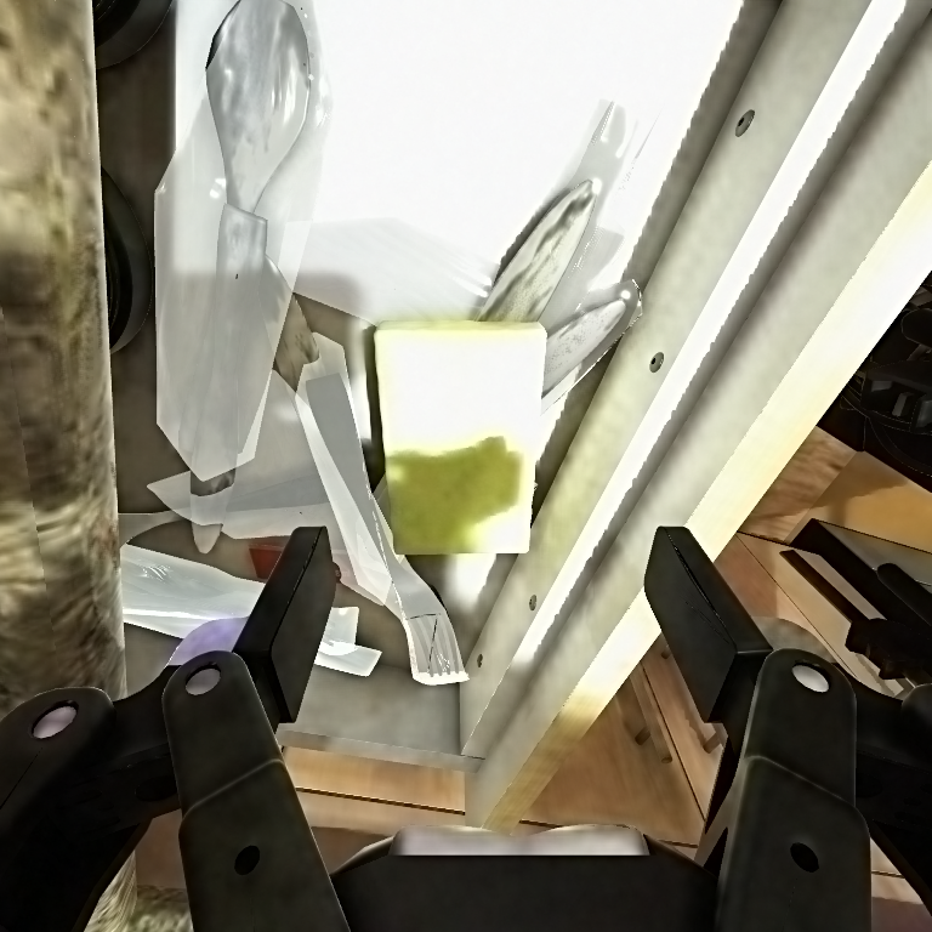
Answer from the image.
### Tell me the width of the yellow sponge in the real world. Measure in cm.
roughly 7 cm

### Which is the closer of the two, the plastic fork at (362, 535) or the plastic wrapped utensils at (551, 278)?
the plastic wrapped utensils

